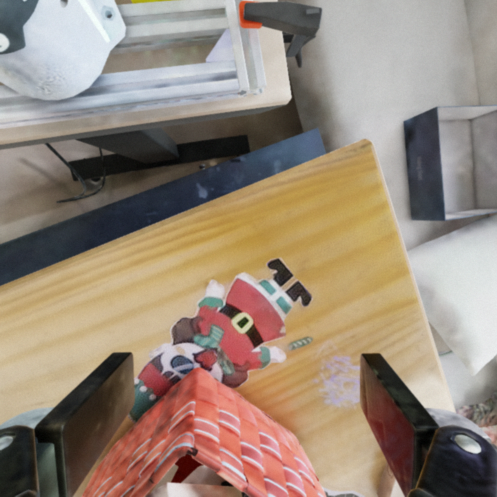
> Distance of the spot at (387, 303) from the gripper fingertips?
Around 0.160 m, I'd say.
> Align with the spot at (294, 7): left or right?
Hmm, right.
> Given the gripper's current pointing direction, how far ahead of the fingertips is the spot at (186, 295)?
Roughly 0.087 m.
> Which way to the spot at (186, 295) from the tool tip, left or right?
Hmm, left.
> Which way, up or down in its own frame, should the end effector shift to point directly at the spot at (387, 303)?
You'd move down.
